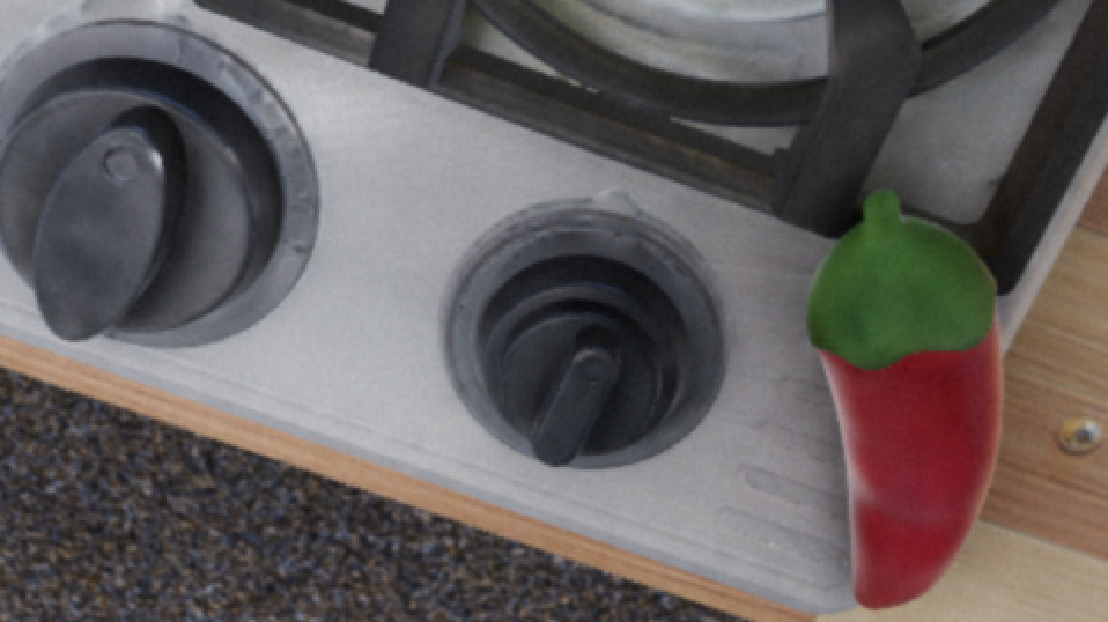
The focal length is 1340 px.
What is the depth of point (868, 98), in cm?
19.1
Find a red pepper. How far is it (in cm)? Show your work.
Pixel: (891, 389)
Edges: (835, 403), (1003, 389)
Apparent size = √((1003 − 835)² + (403 − 389)²) = 169 px
Real size ≈ 2.4 cm
Depth = focal length × real size ÷ apparent size = 1340 × 2.4 ÷ 169 = 19.0 cm
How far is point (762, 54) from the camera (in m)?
0.210
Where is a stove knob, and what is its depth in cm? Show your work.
Pixel: (114, 179)
Edges: (71, 67), (197, 318)
Apparent size = √((197 − 71)² + (318 − 67)²) = 281 px
Real size ≈ 4.5 cm
Depth = focal length × real size ÷ apparent size = 1340 × 4.5 ÷ 281 = 21.5 cm
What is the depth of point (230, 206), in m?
0.215
